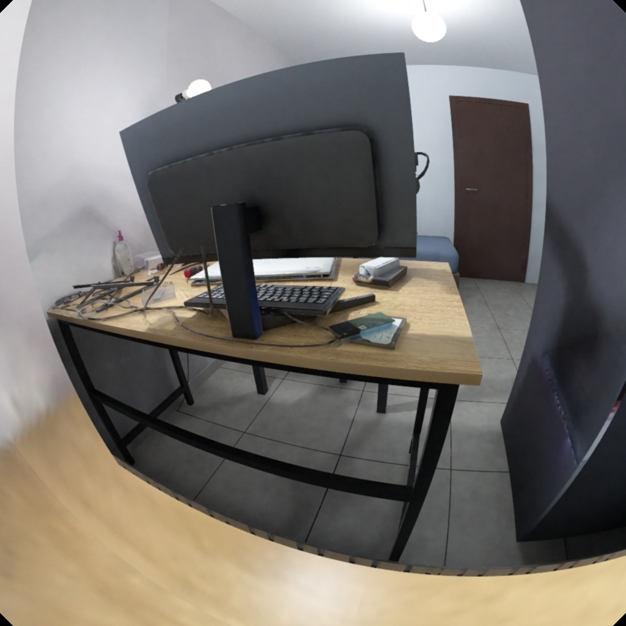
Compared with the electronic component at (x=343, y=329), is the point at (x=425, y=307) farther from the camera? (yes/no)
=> yes
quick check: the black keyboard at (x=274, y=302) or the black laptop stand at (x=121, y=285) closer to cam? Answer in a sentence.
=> The black keyboard is closer to the camera.
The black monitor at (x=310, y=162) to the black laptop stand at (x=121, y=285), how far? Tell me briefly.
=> About 65.0 centimeters apart.
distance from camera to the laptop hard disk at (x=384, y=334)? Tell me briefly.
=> 44.4 centimeters or so.
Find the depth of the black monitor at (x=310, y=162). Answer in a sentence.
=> That's 39.1 centimeters.
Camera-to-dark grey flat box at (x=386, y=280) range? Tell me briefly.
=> About 64.4 centimeters.
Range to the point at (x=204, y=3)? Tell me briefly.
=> Approximately 105.3 centimeters.
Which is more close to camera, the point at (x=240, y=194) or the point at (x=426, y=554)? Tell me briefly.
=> The point at (x=240, y=194), it seems.
